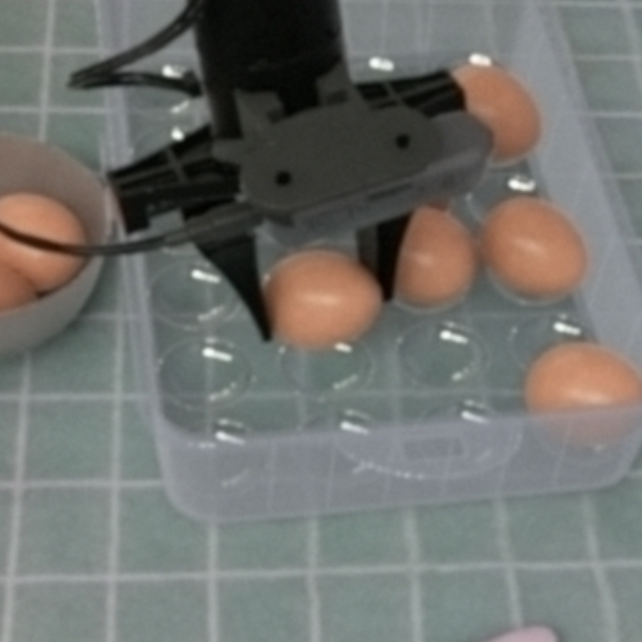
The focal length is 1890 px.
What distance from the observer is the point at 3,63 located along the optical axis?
97.4cm

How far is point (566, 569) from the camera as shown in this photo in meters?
0.768

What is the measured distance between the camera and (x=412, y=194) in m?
0.678

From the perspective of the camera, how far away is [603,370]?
0.772 metres

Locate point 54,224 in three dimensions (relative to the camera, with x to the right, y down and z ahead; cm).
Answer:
(-11.6, -4.2, 83.6)

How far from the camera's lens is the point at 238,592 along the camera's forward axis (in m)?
0.753

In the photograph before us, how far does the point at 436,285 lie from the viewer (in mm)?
838

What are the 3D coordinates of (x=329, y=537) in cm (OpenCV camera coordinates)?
(0.4, 8.9, 77.4)

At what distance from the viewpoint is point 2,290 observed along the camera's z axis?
0.807m

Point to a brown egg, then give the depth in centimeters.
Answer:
(345, 301), 77.6 centimeters

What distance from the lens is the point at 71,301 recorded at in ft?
2.663
